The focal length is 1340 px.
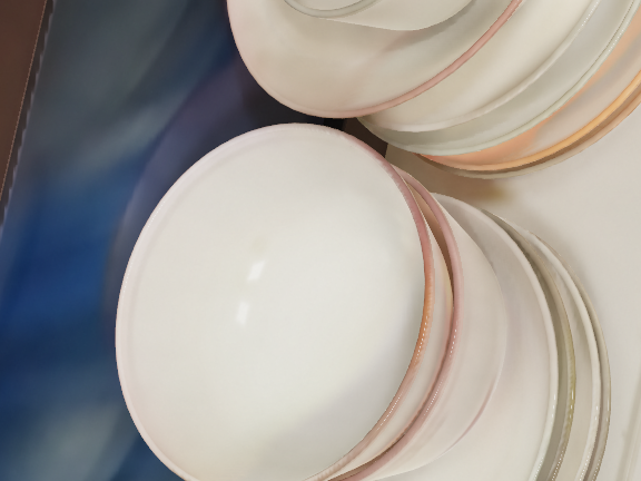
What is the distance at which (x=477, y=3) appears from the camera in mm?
569

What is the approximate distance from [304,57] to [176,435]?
0.589 ft

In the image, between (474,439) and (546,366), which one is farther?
(474,439)

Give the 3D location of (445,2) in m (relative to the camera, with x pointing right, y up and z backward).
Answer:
(0.051, 0.097, -0.547)

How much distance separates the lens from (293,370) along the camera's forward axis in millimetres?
596

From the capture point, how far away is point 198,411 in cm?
58.1

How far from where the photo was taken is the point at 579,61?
0.59 metres

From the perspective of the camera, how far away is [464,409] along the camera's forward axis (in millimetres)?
549

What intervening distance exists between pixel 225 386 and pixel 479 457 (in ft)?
0.38

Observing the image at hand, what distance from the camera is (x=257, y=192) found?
0.59 meters

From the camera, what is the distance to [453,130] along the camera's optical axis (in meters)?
0.60

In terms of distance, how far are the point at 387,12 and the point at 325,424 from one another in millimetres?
176

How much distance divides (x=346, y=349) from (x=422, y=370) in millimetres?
87

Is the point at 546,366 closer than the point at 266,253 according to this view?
Yes

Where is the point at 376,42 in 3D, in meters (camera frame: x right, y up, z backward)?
(0.025, 0.089, -0.603)

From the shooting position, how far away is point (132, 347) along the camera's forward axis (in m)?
0.58

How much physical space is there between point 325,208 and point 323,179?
0.02 meters

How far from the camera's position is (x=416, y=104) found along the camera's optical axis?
0.59 meters

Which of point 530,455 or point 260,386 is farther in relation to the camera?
point 260,386

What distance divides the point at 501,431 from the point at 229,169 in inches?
6.43

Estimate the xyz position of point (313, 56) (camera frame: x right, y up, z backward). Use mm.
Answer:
(-3, 84, -607)
